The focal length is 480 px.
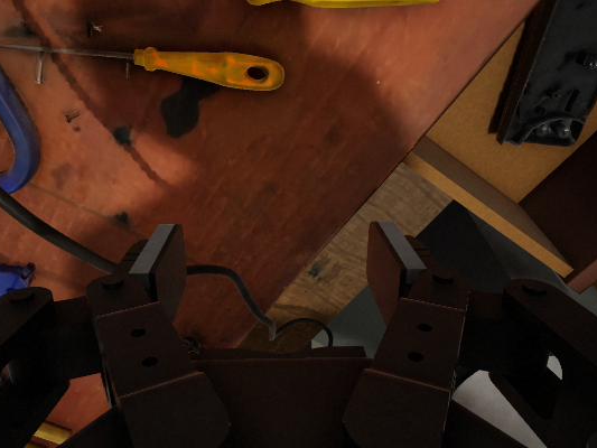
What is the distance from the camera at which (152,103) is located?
0.979ft

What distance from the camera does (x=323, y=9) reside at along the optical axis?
27.2 centimetres

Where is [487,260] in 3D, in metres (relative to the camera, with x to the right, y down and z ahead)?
(0.179, 0.034, 0.462)

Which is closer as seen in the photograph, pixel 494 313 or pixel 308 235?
pixel 494 313

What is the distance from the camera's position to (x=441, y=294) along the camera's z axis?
0.349 feet

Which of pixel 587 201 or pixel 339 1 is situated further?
pixel 587 201

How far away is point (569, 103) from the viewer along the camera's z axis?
40.9 cm

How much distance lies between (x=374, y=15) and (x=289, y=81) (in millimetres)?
61

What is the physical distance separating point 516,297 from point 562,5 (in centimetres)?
36.0

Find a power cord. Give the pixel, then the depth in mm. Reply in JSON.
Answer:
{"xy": [2, 196], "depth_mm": 158}

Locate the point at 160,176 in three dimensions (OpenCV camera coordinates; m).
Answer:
(-0.094, -0.033, 0.324)

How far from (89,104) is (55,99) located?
21mm

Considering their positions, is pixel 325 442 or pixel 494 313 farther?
pixel 494 313

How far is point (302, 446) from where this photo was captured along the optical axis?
2.66 inches

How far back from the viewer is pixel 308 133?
0.309 meters

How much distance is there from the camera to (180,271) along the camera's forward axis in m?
0.148

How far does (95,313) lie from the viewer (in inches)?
3.83

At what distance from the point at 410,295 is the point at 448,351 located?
27mm
